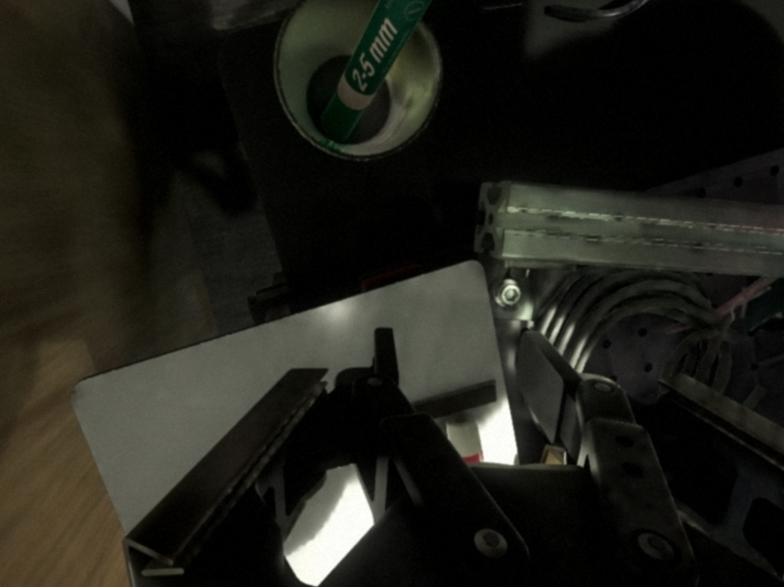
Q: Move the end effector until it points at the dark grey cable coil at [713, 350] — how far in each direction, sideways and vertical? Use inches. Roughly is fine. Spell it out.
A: right seven inches, then down two inches
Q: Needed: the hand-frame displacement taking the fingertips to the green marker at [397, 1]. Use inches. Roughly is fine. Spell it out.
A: left one inch, then up five inches, then forward one inch
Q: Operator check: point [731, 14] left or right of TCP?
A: right
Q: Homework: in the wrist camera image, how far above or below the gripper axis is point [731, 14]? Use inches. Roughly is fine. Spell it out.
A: up six inches
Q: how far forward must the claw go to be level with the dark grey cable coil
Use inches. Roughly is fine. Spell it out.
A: three inches
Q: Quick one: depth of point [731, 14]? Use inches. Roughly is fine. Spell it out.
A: eleven inches
